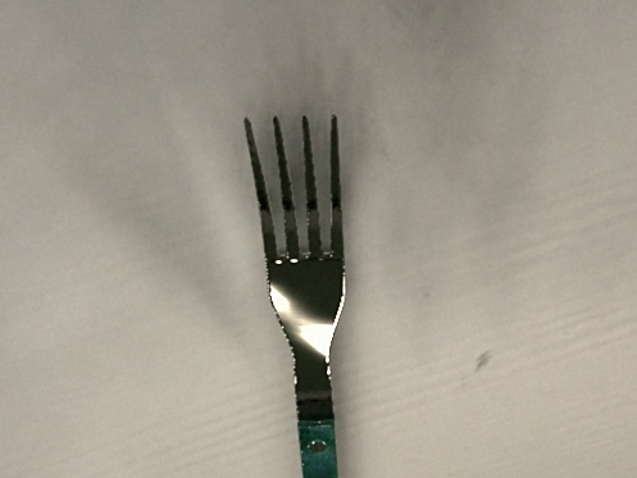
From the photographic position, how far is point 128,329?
7.61 inches

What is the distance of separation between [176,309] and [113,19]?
84 millimetres

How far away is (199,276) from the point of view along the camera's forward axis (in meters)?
0.182

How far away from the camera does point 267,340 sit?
0.644 ft

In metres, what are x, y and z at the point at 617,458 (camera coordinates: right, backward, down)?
(0.111, -0.233, 0.081)

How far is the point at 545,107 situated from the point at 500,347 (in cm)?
8.2

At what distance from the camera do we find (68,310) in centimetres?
18.9

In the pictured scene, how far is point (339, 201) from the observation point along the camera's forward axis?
16.1 cm

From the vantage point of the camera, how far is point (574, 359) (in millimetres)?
202

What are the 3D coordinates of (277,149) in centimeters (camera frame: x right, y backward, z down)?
(-0.9, -14.6, -2.1)

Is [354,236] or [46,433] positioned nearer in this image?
[354,236]

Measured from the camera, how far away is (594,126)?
0.508 ft

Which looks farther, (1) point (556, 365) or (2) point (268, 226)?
(1) point (556, 365)

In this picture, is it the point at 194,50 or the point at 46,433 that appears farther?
the point at 46,433

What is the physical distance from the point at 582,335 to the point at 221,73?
13.5 centimetres

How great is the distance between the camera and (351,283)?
184 mm

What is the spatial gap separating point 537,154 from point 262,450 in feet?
0.459
